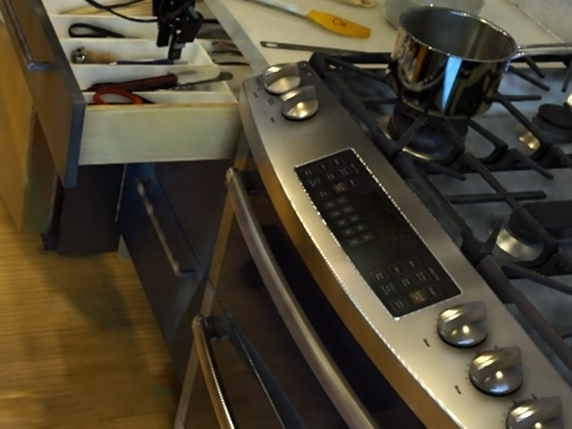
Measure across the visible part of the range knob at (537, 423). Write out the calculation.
True size ≈ 5.5 cm
Endpoints: (505, 427), (564, 421)
Size in the image = √((564 − 505)² + (427 − 421)²) = 59 px
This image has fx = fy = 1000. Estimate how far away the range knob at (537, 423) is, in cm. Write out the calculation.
Distance = focal length × true size ÷ size in the image = 1000 × 5.5 ÷ 59 = 93.2 cm
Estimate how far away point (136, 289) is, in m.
2.470
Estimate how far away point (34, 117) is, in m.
2.289
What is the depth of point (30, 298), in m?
2.378
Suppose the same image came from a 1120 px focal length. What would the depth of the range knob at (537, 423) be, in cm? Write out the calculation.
Distance = focal length × true size ÷ size in the image = 1120 × 5.5 ÷ 59 = 104.4 cm
